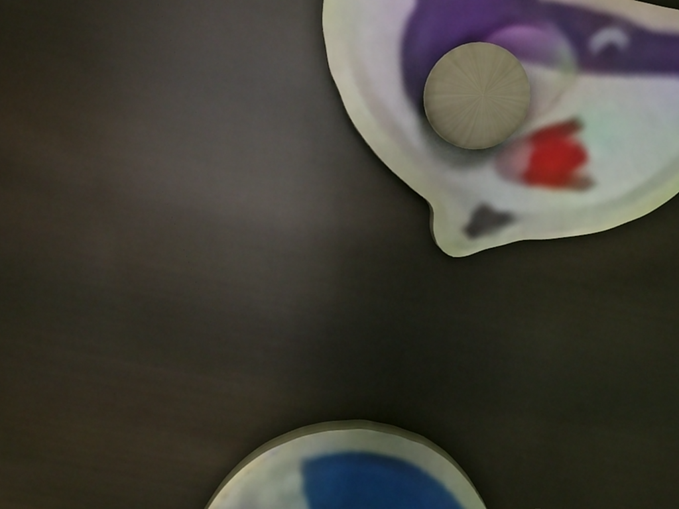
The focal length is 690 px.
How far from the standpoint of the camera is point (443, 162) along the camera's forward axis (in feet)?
0.311

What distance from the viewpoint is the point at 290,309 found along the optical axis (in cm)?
10.2

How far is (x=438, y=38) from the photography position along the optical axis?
0.092 m

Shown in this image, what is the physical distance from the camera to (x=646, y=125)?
3.73 inches

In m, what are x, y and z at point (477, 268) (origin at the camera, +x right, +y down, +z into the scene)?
(0.020, 0.002, 0.101)

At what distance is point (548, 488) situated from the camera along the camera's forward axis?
0.353 ft

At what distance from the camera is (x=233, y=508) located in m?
0.103

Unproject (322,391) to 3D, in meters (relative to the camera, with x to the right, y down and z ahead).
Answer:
(-0.003, 0.021, 0.104)

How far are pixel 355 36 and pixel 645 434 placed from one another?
0.074 m

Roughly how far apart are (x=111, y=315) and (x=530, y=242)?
0.204 feet

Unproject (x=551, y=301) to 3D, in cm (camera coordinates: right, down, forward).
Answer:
(3.1, 0.7, 10.2)

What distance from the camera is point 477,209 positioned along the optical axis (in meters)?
0.096

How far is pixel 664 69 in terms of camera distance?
0.094 m

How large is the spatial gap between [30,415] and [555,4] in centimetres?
9.5

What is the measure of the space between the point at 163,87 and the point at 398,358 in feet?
0.170

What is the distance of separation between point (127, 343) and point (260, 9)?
52 millimetres

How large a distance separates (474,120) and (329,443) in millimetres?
51

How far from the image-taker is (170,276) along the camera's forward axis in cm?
10.0
